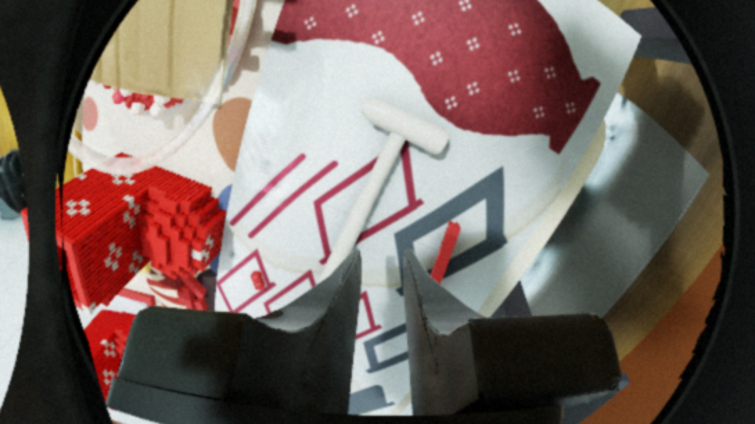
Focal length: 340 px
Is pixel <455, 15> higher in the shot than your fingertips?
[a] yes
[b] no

a

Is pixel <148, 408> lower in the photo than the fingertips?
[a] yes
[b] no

a

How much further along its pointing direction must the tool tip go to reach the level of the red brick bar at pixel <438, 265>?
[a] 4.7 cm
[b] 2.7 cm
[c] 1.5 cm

b

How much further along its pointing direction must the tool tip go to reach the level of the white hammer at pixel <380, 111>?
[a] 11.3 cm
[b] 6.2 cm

b

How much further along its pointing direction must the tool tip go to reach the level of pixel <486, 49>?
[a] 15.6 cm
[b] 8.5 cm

b

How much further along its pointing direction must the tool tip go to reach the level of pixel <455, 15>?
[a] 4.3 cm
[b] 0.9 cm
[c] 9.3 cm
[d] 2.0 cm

c

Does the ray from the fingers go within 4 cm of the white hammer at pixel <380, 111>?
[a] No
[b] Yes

b

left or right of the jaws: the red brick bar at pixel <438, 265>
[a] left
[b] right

b

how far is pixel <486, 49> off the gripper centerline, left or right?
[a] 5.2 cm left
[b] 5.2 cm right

b

